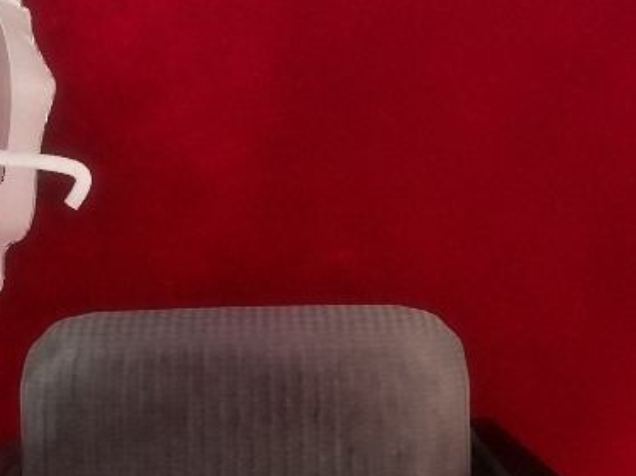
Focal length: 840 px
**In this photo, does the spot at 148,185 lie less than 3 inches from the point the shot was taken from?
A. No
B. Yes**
A

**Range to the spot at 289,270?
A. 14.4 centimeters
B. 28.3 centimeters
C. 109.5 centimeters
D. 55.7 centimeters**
A

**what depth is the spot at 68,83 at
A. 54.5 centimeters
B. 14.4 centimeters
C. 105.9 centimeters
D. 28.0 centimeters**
B

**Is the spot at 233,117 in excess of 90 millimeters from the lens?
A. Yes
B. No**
A

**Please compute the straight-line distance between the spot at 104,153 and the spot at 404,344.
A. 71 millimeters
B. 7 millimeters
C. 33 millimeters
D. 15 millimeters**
A

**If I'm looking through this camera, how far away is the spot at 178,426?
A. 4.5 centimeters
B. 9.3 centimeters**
B

